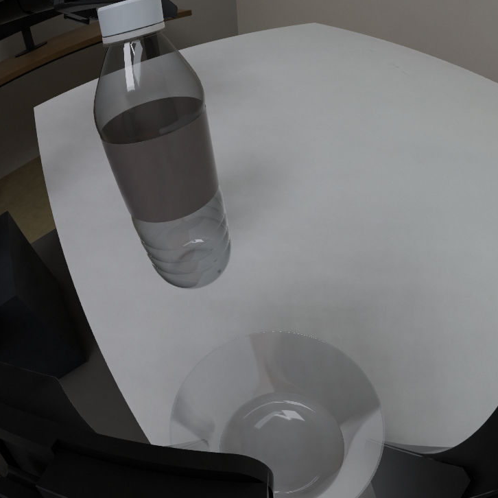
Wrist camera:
What is the distance that the fingertips are from the point at <136, 330>? [centimetres] No need to be exact. Number only.
12

How far must the end effector move forward until its tips are level with the clear bottle seen at <191, 237>? [centimetres] No need to be exact. Number only.
6

Right or left: which way to slide the gripper toward the clear bottle seen at <191, 237>?
left

Left/right offset of the point at <443, 378> with respect to the end effector? [centimetres] No need to be exact. Number only. Use signs: + is left.
-9

What's the planar correction from the current tool axis to the point at <421, 274>? [centimetres] No need to be exact. Number only. Use signs: + is left and up.
(-10, 5)

Does the TCP fall short of the point at <443, 378> after 2 cm along its heading?
yes

How far must the end effector move forward until its tips are level with the point at <421, 274>? [centimetres] No need to be exact. Number only.
11

